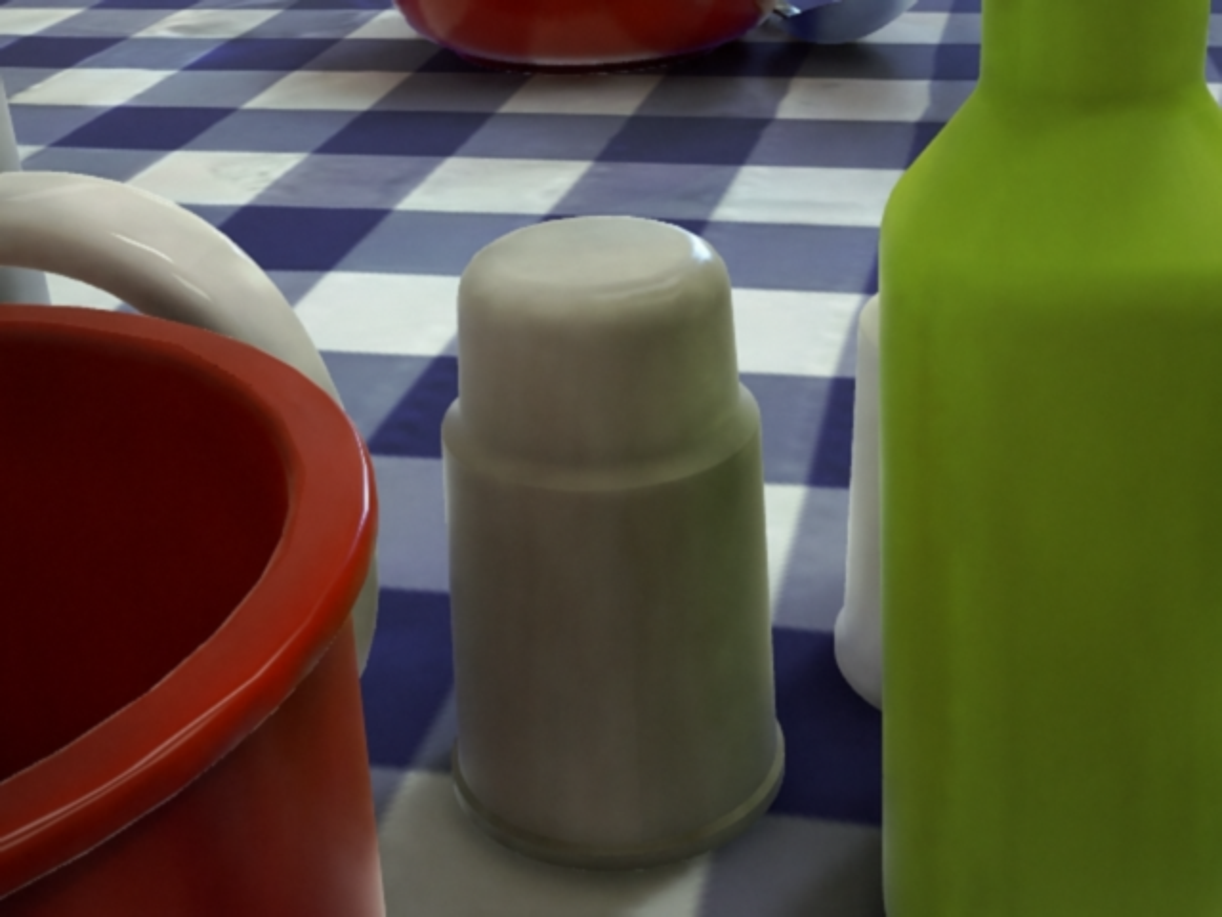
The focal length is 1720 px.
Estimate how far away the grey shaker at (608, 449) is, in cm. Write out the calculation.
Real size ≈ 7.7 cm
Edge pixels: (601, 216), (621, 870)
Apparent size = sqrt((621 - 601)^2 + (870 - 216)^2) = 654 px
Distance from the camera = focal length * real size / apparent size = 1720 * 7.7 / 654 = 20.3 cm
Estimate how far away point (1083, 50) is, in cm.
14.8
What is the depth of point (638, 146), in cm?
46.8
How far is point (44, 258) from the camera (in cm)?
17.1
